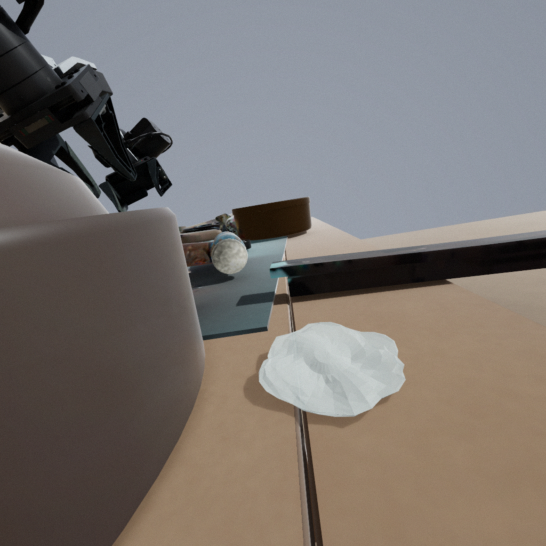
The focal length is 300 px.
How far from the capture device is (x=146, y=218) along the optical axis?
68 mm

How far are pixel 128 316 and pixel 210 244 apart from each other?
0.620ft

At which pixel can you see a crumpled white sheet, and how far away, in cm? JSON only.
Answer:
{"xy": [296, 374], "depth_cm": 8.3}

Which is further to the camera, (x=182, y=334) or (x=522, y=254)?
(x=522, y=254)

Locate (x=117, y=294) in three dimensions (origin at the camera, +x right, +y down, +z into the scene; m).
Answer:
(-0.028, 0.004, 0.054)

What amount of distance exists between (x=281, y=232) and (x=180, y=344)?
13.29 inches

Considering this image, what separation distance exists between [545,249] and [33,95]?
37.4 centimetres

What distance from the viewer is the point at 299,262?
15.7 centimetres

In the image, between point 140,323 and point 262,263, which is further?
point 262,263

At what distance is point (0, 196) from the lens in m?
0.059

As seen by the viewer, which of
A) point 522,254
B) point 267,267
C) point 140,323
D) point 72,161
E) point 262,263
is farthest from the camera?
point 72,161

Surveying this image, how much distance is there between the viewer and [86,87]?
0.268m

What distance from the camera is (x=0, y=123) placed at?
0.260 m

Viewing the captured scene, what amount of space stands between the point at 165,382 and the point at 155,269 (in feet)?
0.082

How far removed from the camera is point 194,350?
88 millimetres

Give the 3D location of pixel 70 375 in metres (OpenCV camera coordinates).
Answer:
(-0.030, 0.015, 0.044)

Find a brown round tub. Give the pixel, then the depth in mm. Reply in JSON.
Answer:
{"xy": [266, 220], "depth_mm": 401}

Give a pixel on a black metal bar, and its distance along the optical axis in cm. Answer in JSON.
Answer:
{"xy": [305, 283], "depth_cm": 15.7}

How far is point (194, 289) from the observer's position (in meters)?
0.209

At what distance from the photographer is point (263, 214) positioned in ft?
1.310
